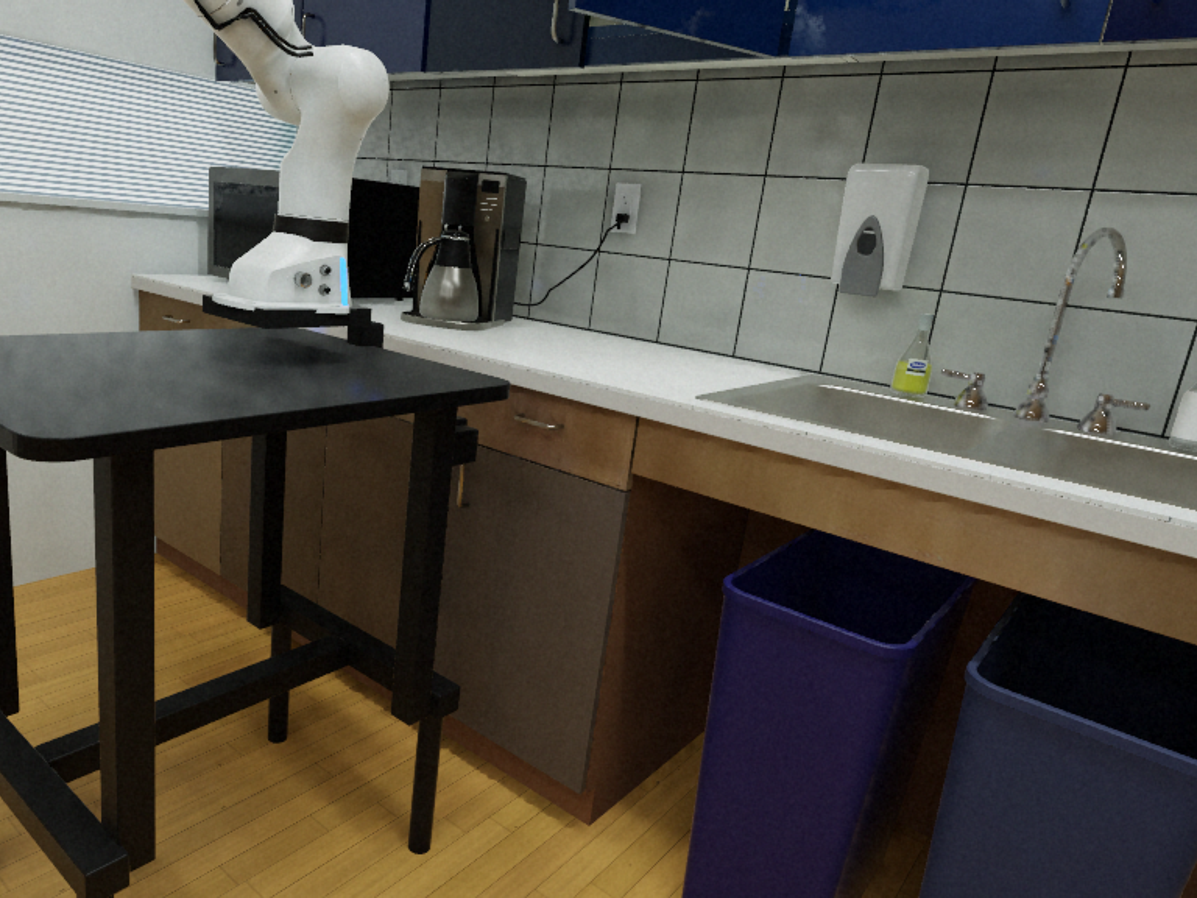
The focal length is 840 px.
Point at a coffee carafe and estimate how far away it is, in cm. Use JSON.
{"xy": [454, 267], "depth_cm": 193.7}
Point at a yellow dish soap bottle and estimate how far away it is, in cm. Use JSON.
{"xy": [906, 368], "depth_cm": 160.3}
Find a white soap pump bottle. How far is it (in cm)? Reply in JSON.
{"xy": [1186, 432], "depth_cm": 134.4}
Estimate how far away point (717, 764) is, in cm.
138.8
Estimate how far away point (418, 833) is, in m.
1.557
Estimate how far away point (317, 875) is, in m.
1.495
